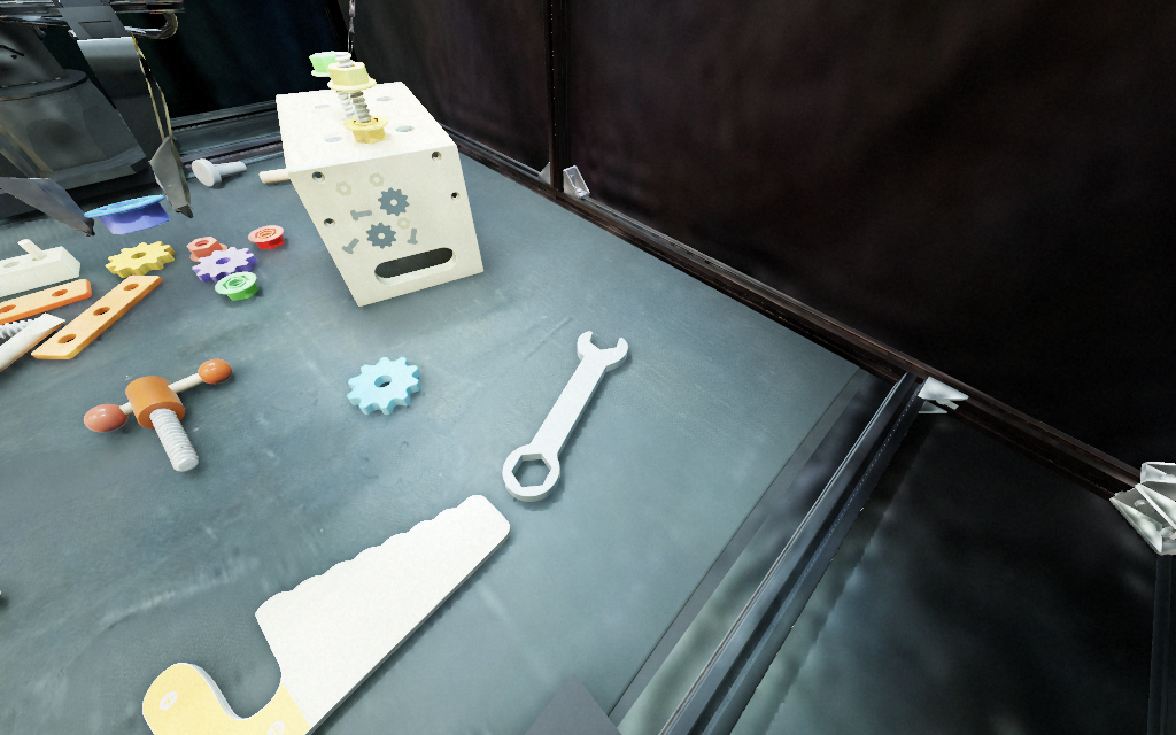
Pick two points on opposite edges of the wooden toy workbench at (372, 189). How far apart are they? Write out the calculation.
Actual size: about 12.6 cm
Edges: (303, 204), (461, 170)
Size in pixels = sqrt((461 - 303)^2 + (204 - 170)^2) = 162 px
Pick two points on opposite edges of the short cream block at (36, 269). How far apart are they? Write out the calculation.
Actual size: about 4.4 cm
Edges: (29, 240), (41, 286)
Size in pixels = sqrt((41 - 29)^2 + (286 - 240)^2) = 48 px
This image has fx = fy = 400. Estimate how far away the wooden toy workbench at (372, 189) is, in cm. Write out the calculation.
Depth = focal length * actual size / size in pixels = 400 * 12.6 / 162 = 31.1 cm
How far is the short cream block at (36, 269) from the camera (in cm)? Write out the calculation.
Depth = focal length * actual size / size in pixels = 400 * 4.4 / 48 = 36.7 cm
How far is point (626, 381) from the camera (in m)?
0.334
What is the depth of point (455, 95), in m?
0.613
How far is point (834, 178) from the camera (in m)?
0.313
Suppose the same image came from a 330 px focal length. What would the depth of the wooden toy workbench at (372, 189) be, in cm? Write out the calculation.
Depth = focal length * actual size / size in pixels = 330 * 12.6 / 162 = 25.7 cm
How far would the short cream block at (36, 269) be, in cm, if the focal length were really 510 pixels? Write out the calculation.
Depth = focal length * actual size / size in pixels = 510 * 4.4 / 48 = 46.8 cm
